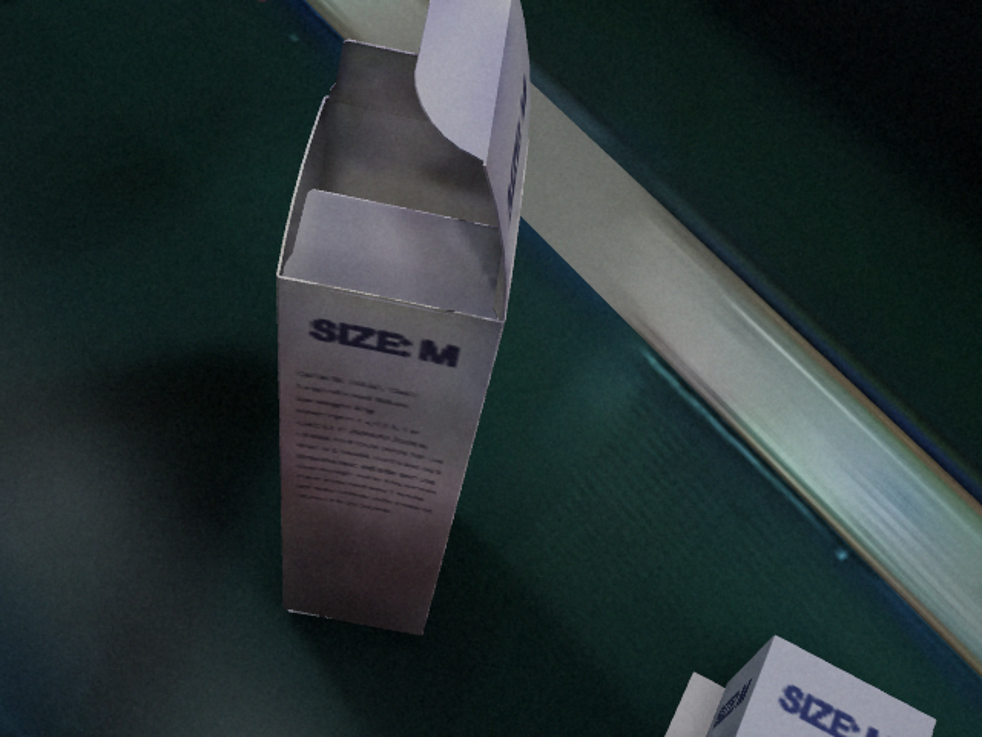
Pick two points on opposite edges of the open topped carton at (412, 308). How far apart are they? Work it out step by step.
Physical size ≈ 4.5 cm
Edges: (276, 288), (504, 323)
Apparent size = √((504 - 276)² + (323 - 288)²) = 231 px
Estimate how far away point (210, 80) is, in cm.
48.9
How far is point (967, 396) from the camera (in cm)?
46.0
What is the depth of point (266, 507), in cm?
39.1
